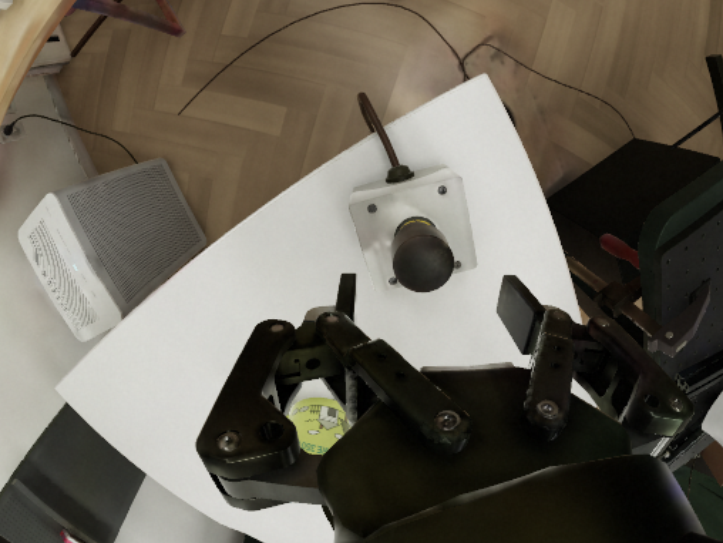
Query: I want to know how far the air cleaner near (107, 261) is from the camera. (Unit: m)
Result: 0.625 meters
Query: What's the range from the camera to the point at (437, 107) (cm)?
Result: 24.7 centimeters
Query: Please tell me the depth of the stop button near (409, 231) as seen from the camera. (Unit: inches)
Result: 7.8 inches
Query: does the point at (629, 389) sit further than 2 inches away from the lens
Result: Yes
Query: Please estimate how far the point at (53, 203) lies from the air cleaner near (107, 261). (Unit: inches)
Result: 7.5 inches
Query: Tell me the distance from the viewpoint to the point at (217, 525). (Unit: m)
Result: 0.849 meters
